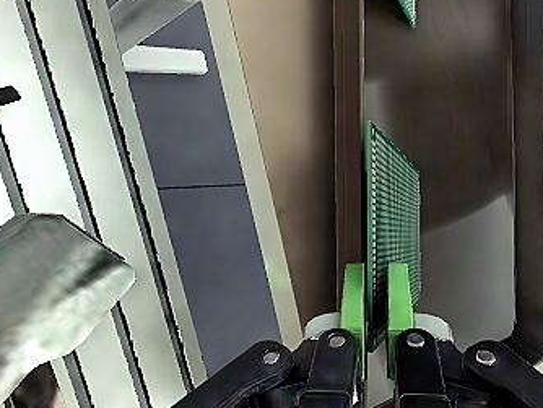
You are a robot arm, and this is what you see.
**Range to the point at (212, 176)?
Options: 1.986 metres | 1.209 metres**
1.209 metres

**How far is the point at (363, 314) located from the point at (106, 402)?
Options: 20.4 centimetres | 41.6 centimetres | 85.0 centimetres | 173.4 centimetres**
20.4 centimetres

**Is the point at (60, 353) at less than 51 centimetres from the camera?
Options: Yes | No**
Yes

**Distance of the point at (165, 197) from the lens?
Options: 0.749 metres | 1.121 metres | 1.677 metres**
1.121 metres

